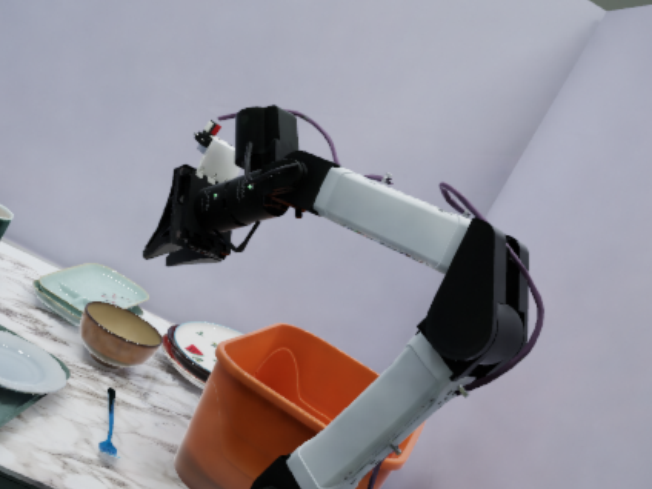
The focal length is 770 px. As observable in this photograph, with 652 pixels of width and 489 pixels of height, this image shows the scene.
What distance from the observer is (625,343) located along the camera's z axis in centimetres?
98.7

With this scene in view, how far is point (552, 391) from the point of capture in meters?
1.074

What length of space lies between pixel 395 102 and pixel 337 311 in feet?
1.410

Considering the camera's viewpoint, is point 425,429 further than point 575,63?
No

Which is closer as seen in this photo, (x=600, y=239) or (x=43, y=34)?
(x=600, y=239)

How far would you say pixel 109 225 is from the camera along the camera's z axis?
1481 millimetres

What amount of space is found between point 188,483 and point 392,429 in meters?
0.360

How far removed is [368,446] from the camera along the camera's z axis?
2.384 feet

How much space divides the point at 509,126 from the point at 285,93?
443mm

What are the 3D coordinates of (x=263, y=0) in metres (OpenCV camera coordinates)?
(-0.116, -0.451, 1.438)

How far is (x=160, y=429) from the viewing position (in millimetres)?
1066

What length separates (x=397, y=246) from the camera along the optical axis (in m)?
0.755

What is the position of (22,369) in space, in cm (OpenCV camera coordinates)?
(-39.4, 16.2, 98.0)

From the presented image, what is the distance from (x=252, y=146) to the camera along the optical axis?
875 mm

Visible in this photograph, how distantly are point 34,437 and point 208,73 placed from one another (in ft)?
2.625

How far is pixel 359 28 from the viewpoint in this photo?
1.466 m

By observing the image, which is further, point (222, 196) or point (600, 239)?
point (600, 239)
